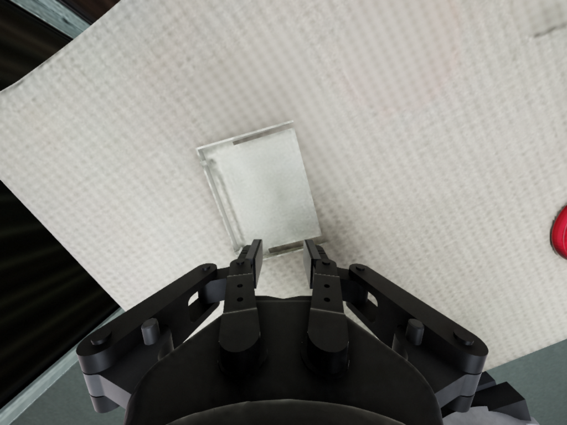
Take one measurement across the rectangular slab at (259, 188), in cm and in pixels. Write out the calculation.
Physical size ≈ 14.4 cm
Edges: (244, 134), (279, 256)
Size in the image = √((279 − 244)² + (256 − 134)²) = 127 px
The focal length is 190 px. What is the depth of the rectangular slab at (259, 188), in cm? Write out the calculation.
Distance = focal length × physical size ÷ size in the image = 190 × 14.4 ÷ 127 = 21.5 cm
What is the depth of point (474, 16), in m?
0.175
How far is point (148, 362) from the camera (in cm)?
6.2
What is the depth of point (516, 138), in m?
0.199
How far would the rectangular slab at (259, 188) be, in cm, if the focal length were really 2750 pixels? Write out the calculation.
Distance = focal length × physical size ÷ size in the image = 2750 × 14.4 ÷ 127 = 311.8 cm
